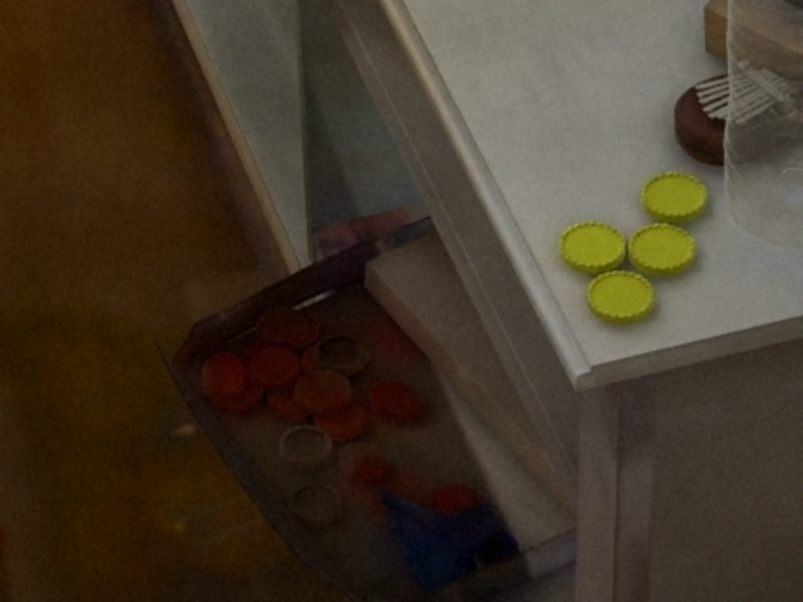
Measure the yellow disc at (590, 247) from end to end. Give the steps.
Real span ≈ 3.1 cm
Edge pixels: (560, 247), (625, 247)
Span in the image = 625 − 560 = 65 px
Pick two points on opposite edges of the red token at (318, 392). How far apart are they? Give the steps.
Real span ≈ 3.5 cm
Edge pixels: (293, 392), (350, 392)
Span in the image = 350 − 293 = 57 px
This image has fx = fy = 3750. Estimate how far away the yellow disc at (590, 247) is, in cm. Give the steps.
Distance from the camera = focal length × real span ÷ span in the image = 3750 × 3.1 ÷ 65 = 178.8 cm
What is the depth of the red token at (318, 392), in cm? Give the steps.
Distance from the camera = focal length × real span ÷ span in the image = 3750 × 3.5 ÷ 57 = 230.3 cm
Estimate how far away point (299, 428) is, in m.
2.283
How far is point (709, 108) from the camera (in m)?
1.829
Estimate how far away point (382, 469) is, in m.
2.255
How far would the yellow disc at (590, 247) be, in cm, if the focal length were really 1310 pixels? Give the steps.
Distance from the camera = focal length × real span ÷ span in the image = 1310 × 3.1 ÷ 65 = 62.5 cm
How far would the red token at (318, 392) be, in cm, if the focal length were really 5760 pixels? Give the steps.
Distance from the camera = focal length × real span ÷ span in the image = 5760 × 3.5 ÷ 57 = 353.7 cm
